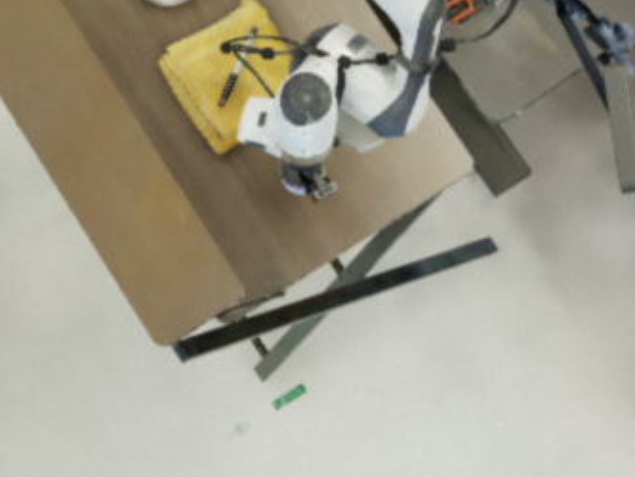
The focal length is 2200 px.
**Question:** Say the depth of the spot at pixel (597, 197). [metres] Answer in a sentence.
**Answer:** From the lens, the spot at pixel (597, 197) is about 3.98 meters away.

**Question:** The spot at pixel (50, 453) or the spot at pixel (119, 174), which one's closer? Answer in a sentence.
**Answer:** Between the spot at pixel (119, 174) and the spot at pixel (50, 453), the one closer to the camera is the spot at pixel (119, 174).

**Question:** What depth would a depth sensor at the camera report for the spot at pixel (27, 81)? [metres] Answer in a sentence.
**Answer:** From the lens, the spot at pixel (27, 81) is about 3.19 meters away.

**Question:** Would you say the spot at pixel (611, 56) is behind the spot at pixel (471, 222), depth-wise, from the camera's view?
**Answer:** No.

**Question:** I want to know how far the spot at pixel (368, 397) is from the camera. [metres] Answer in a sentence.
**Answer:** The range from the camera to the spot at pixel (368, 397) is 3.92 meters.

